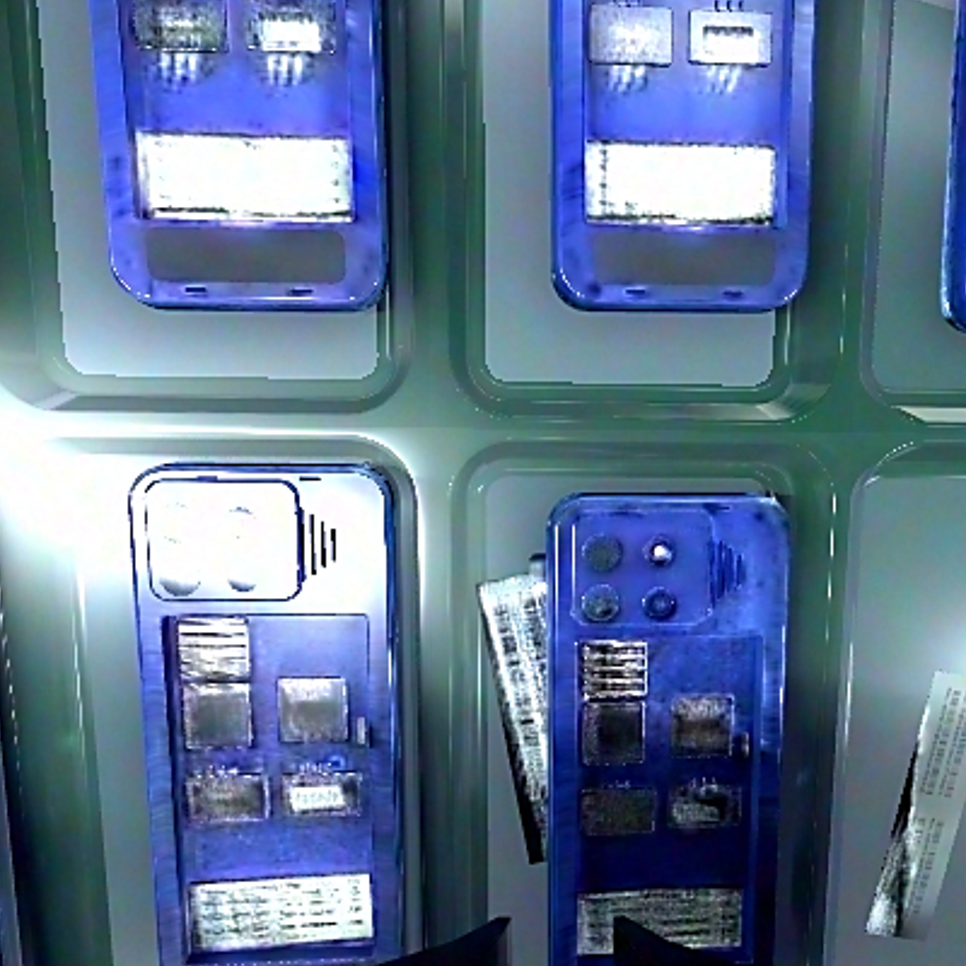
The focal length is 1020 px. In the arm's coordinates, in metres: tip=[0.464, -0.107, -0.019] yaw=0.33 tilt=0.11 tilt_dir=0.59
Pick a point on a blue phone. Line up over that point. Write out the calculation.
Blue phone: at (703, 112)
Spot straight below the gripper: (541, 846)
Error right in the image ≈ 0.035 m
Error up in the image ≈ 0.168 m
Image right, in the arm's axes = (cos(yaw), sin(yaw)) = (cos(0.33), sin(0.33)) = (0.946, 0.324)
Image up, in the arm's axes = (-sin(yaw), cos(yaw)) = (-0.324, 0.946)
Move = error right × image right + error up × image up = 0.035 × (0.946, 0.324) + 0.168 × (-0.324, 0.946) = (-0.021, 0.170) m
Target = tip + move = (0.464, -0.107) + (-0.021, 0.170) = (0.443, 0.063) m
Length of the move = √((-0.021)² + 0.170²) = 0.171 m
Lined up before the move (within 0.02 m)? 0.171 ≥ 0.02, so no
